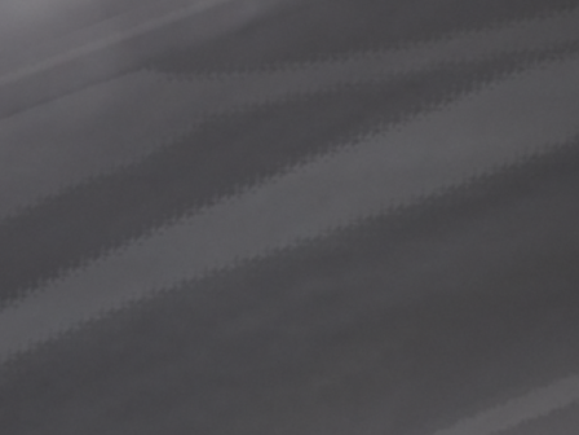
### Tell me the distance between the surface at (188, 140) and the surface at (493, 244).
Close to 37 millimetres.

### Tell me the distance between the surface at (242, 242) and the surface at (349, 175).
Close to 10 millimetres.

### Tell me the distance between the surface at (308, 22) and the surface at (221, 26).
Close to 7 millimetres.

